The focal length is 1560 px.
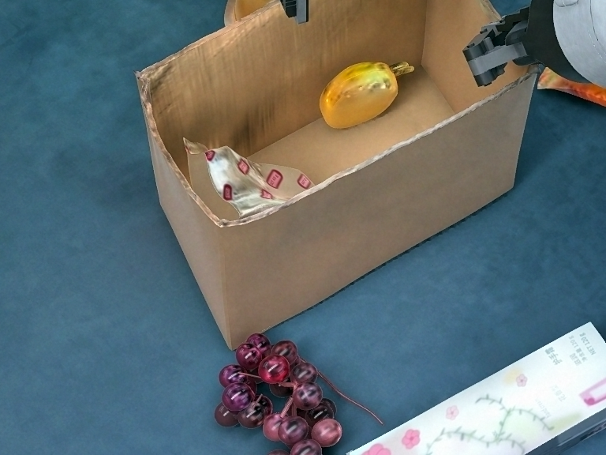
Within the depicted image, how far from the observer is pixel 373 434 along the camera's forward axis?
105.9 centimetres

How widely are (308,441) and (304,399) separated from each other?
28mm

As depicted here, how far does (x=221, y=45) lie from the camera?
1.03 metres

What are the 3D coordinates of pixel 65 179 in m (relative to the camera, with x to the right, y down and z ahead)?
(-0.176, -0.035, 1.156)

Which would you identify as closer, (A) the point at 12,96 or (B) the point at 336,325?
(B) the point at 336,325

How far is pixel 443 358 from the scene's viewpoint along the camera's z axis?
3.562 ft

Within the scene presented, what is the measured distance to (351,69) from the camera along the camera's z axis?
3.684 feet

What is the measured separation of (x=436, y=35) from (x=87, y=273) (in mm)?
308

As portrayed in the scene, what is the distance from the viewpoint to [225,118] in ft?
3.60

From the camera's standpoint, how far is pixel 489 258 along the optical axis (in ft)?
3.68

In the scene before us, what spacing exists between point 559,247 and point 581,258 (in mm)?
18

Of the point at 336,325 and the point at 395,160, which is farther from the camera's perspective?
the point at 336,325

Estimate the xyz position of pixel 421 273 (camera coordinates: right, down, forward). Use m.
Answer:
(0.085, 0.033, 1.117)

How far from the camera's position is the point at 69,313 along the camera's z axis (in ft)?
3.62

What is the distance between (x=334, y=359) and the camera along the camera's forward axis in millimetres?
1086

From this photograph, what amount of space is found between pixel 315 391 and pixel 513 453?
135mm

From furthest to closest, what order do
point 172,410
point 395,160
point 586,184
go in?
point 586,184, point 172,410, point 395,160
